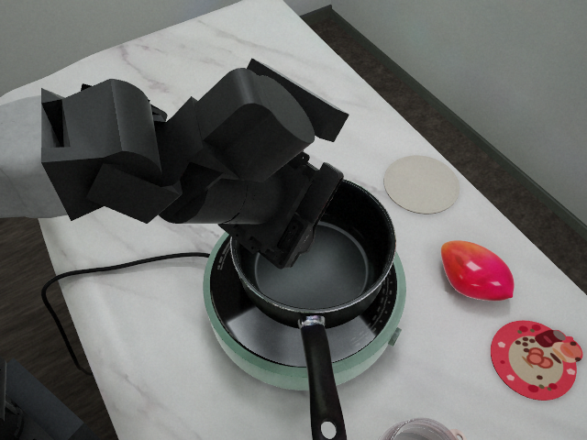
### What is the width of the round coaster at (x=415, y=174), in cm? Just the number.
12.2

